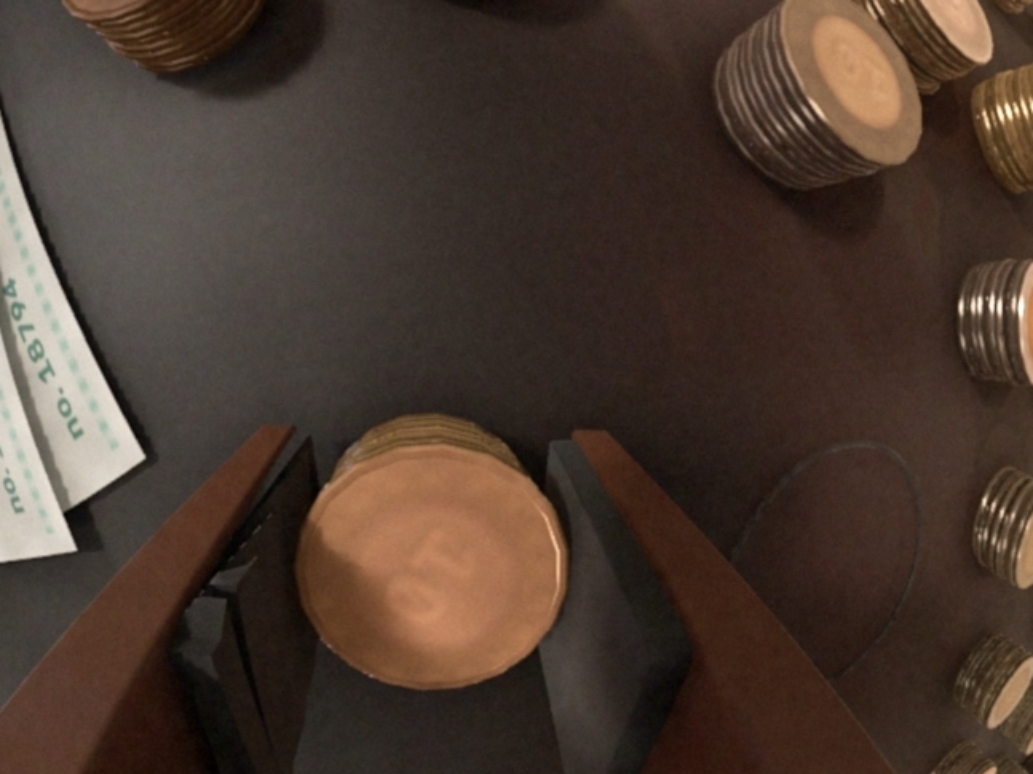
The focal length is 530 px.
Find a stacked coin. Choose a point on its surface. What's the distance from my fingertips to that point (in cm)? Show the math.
Where the fingertips would meet: at (433, 528), depth ≈ 6.6 cm
Stacked coin: at (387, 580), depth ≈ 4.9 cm
Forward = object depth - fingertip depth = 4.9 - 6.6 = -1.7 cm
Right of the fingertips ≈ -0.4 cm
Down from the fingertips ≈ 0.2 cm
Total distance = √(forward² + right² + down²) = √((-1.7)² + (-0.4)² + 0.2²) = 1.8 cm
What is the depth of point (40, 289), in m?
0.07
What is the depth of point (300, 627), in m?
0.05
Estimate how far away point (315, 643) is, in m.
0.06
